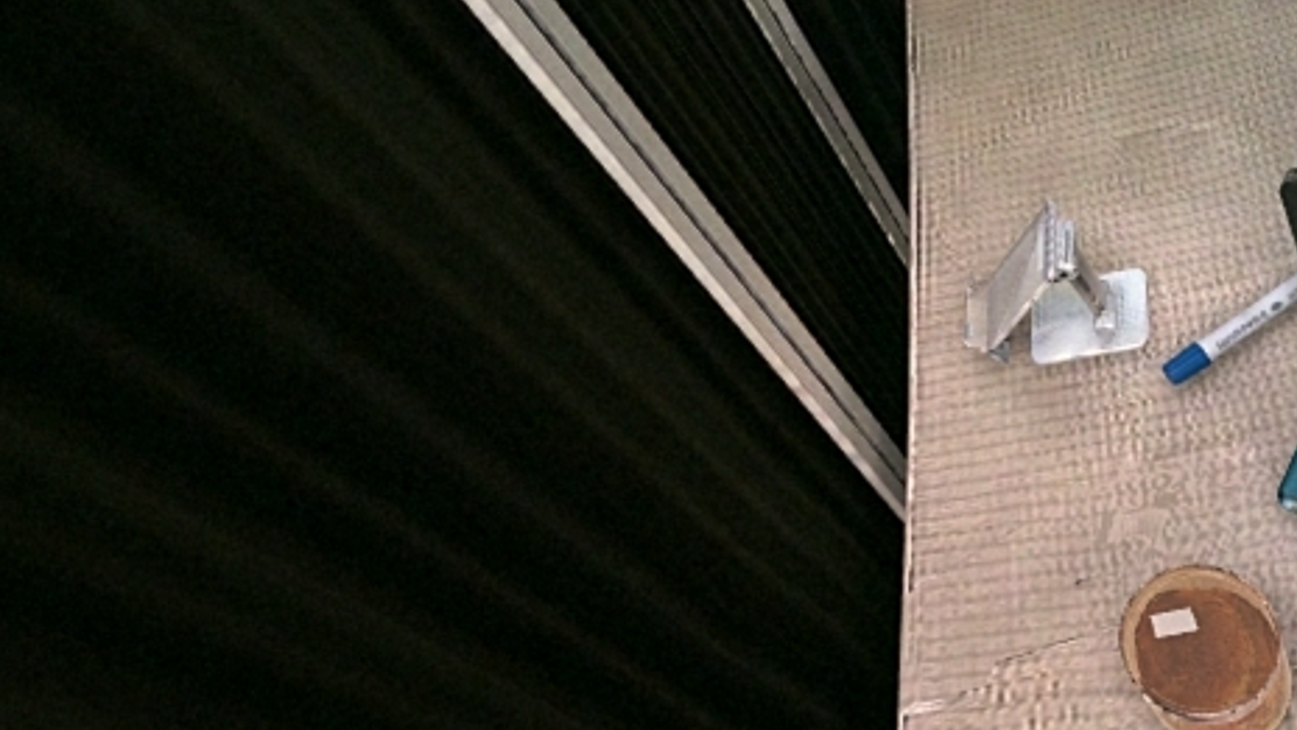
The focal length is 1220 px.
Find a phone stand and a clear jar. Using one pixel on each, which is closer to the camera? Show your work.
Phone stand: at (1116, 317), depth: about 80.6 cm
Clear jar: at (1276, 709), depth: about 62.3 cm
Compare the depths: 62.3 < 80.6
Closer: clear jar
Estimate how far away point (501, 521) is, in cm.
49.2
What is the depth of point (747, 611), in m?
0.67
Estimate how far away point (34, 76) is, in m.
0.34
